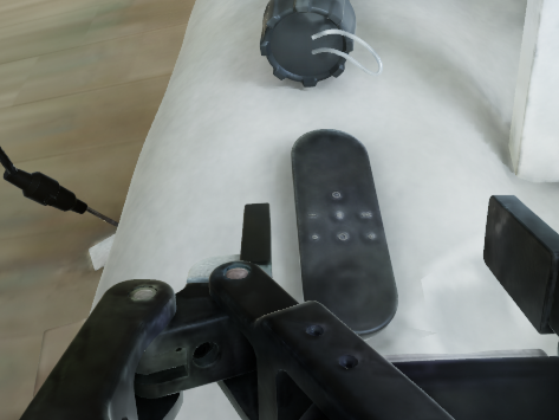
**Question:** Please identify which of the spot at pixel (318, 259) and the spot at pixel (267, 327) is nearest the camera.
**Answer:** The spot at pixel (267, 327)

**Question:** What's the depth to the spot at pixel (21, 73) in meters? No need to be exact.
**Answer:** 1.32 meters

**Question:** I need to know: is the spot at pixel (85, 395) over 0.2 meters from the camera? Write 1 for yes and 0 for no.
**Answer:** 0

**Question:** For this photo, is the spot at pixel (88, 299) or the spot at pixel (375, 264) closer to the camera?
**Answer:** The spot at pixel (375, 264)

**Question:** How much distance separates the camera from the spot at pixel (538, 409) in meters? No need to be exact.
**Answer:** 0.09 meters

